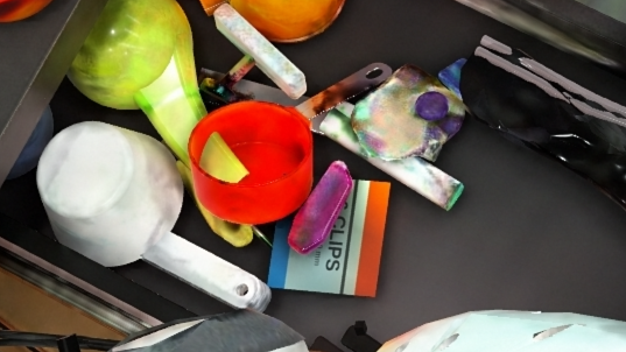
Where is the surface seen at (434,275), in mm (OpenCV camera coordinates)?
(73, 60, 1632)

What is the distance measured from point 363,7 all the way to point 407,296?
187 millimetres

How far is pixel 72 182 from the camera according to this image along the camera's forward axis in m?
1.615

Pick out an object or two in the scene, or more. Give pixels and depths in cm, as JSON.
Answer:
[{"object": "white measuring cup", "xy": [103, 210], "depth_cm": 160.5}, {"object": "flat rounded slab", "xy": [434, 110], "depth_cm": 163.1}, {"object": "purple elongated block", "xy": [307, 225], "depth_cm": 161.8}, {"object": "whitish rectangular bar", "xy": [273, 63], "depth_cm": 163.0}]

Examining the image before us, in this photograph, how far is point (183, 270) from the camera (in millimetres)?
1632

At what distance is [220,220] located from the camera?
1.643 meters

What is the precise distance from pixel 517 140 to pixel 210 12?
21.3cm

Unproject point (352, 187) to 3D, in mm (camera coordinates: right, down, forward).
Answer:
(24, 7, 1624)

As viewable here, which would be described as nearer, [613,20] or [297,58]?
[613,20]

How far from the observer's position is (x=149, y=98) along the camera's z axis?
165.3 centimetres

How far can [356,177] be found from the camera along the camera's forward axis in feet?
5.436

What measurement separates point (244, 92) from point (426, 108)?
116 mm

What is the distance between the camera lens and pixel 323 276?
5.340 feet

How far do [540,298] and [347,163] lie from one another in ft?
0.480

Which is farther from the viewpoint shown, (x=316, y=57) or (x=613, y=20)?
(x=316, y=57)

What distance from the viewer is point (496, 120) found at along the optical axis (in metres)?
1.630

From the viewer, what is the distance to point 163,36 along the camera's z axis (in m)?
1.646
